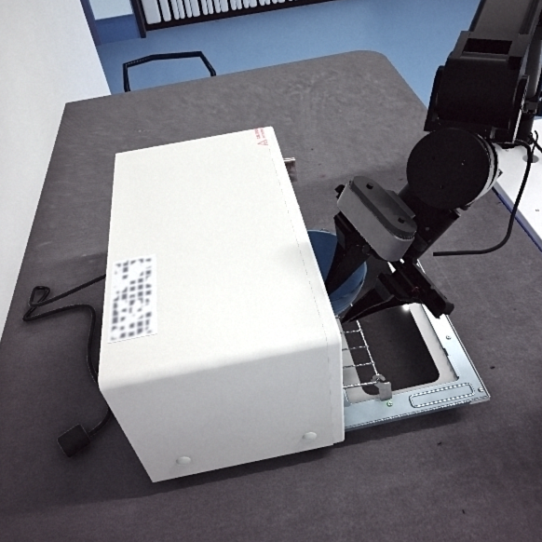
<question>In terms of distance to the camera, which is greater: the black power cord at pixel (32, 304) or pixel (539, 518)?</question>
<answer>the black power cord at pixel (32, 304)</answer>
<question>Which of pixel (456, 164) or pixel (182, 211) is the shorter distance from the camera?</question>
<answer>pixel (456, 164)</answer>
<question>Compute the norm of the vector from pixel (539, 518) to the black power cord at pixel (32, 304).</question>
<answer>approx. 66.5 cm</answer>
<question>Tell me the distance from the viewpoint to pixel (296, 521).</question>
<answer>approx. 55.0 cm</answer>
<question>Is pixel (409, 443) in front of pixel (28, 249), as seen from the camera? Reply YES or NO.</question>
<answer>YES</answer>
<question>Camera-to-pixel (413, 137) range?</question>
<answer>approx. 102.1 cm</answer>
